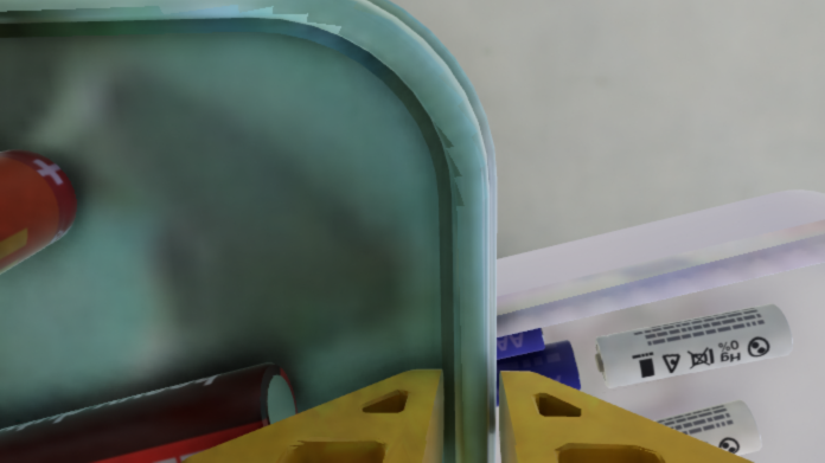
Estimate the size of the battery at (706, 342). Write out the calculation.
True size ≈ 4.9 cm
Endpoints: (596, 363), (789, 327)
Size in pixels = √((789 − 596)² + (363 − 327)²) = 196 px
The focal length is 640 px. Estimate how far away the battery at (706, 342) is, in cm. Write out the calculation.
Depth = focal length × true size / size in pixels = 640 × 4.9 / 196 = 16.0 cm
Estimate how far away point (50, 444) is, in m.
0.084
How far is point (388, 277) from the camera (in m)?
0.090
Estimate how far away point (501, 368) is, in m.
0.168
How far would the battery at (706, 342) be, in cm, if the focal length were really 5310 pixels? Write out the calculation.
Depth = focal length × true size / size in pixels = 5310 × 4.9 / 196 = 132.8 cm
